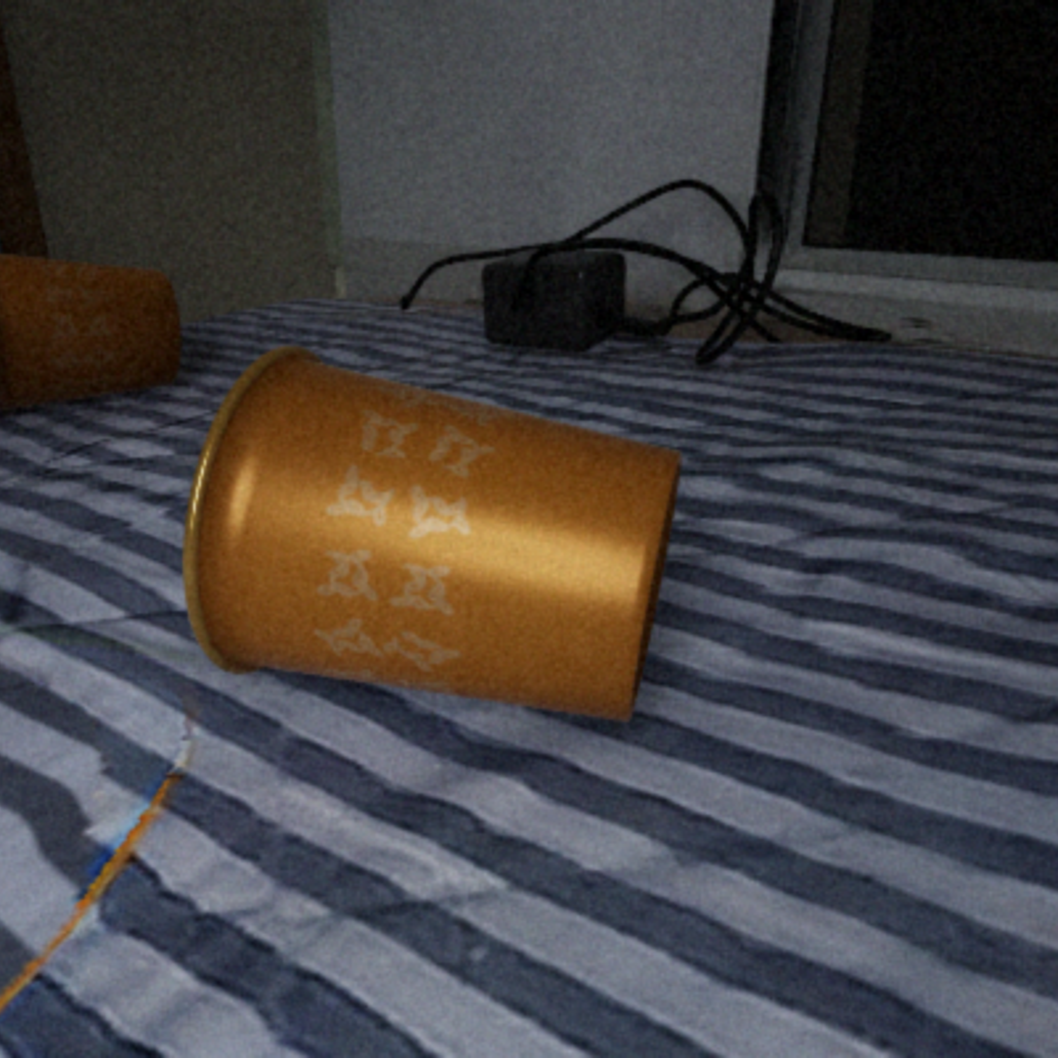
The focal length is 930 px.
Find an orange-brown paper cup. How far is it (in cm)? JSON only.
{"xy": [35, 324], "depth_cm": 37.6}
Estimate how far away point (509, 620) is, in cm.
16.1
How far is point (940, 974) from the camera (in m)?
0.129
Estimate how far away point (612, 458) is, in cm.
16.6
